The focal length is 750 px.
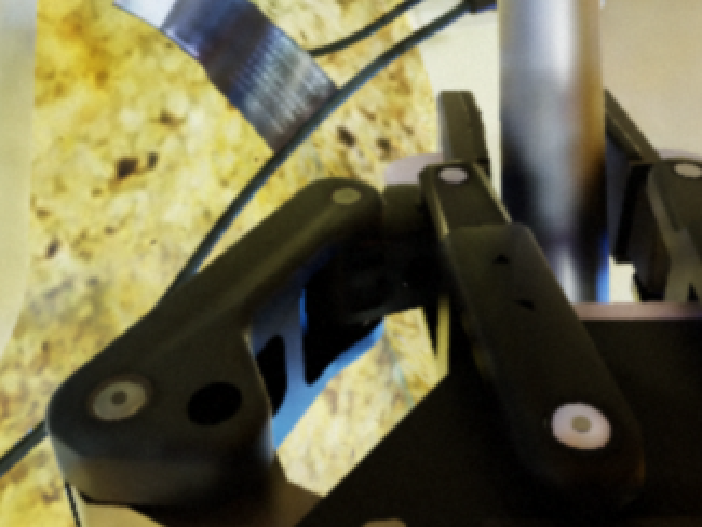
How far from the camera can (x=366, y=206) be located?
0.115 meters

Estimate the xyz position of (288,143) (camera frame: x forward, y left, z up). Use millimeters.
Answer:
(326, 27, 54)

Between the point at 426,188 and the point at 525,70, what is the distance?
3.2cm

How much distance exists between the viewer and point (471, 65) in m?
0.443

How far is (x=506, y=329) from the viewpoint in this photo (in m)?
0.084

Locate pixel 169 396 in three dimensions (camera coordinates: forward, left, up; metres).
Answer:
(0.085, 0.019, -0.013)

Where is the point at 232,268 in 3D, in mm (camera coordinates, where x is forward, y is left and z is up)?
(102, 15, 0)

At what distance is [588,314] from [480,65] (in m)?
0.368

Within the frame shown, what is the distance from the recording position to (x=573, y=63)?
0.128m

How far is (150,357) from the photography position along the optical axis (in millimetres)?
89

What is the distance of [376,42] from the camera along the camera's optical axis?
44.7cm

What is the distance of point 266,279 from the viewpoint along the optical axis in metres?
0.099

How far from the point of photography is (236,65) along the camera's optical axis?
32.8 cm

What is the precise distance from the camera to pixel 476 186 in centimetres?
11.8
